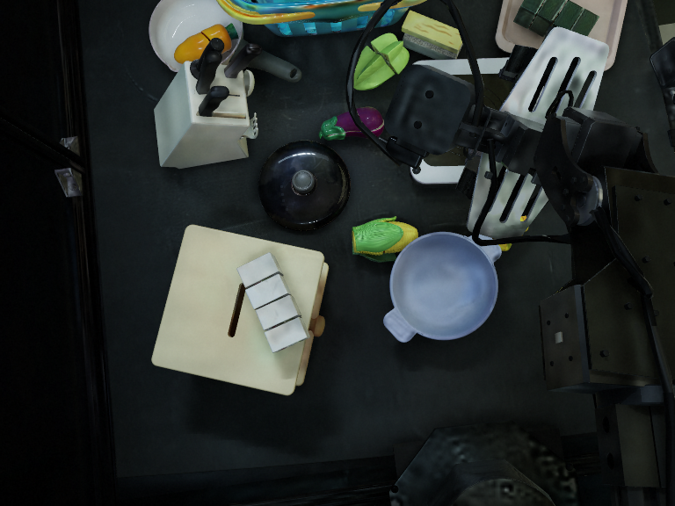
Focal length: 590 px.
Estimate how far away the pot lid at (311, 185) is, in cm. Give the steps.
Actual span ≈ 11.5 cm
Edges: (257, 185), (350, 185)
Span in pixels = 350 - 257 = 93 px
Distance = focal length · actual span / span in pixels = 590 · 11.5 / 93 = 73.0 cm
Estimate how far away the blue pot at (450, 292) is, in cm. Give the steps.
Actual span ≈ 12.2 cm
Edges: (435, 339), (452, 232)
Span in pixels = √((452 - 435)² + (339 - 232)²) = 108 px
Distance = focal length · actual span / span in pixels = 590 · 12.2 / 108 = 66.6 cm
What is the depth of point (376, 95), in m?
0.747
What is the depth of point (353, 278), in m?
0.716
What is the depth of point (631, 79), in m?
0.736
